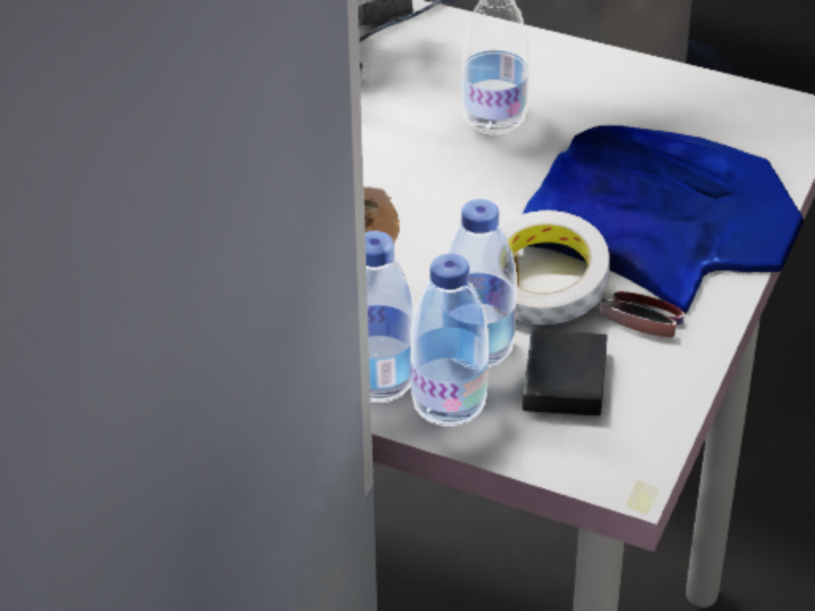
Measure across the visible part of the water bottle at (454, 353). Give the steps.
True size: about 6.4 cm
Edges: (411, 353), (488, 353)
Size in the image = 488 - 411 = 77 px
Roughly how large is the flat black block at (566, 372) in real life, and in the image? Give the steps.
True size: about 6.6 cm
Edges: (527, 369), (604, 376)
Size in the image = sqrt((604 - 527)^2 + (376 - 369)^2) = 77 px
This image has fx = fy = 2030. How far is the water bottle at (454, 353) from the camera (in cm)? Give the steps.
Depth = focal length * true size / size in the image = 2030 * 6.4 / 77 = 168.7 cm
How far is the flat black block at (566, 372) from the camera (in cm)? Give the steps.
Depth = focal length * true size / size in the image = 2030 * 6.6 / 77 = 174.0 cm
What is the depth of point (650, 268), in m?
1.827
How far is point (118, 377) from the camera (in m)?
1.200
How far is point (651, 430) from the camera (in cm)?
170.3
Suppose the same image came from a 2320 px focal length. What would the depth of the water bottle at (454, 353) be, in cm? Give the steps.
Depth = focal length * true size / size in the image = 2320 * 6.4 / 77 = 192.8 cm
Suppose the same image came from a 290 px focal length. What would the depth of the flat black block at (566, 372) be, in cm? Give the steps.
Depth = focal length * true size / size in the image = 290 * 6.6 / 77 = 24.9 cm
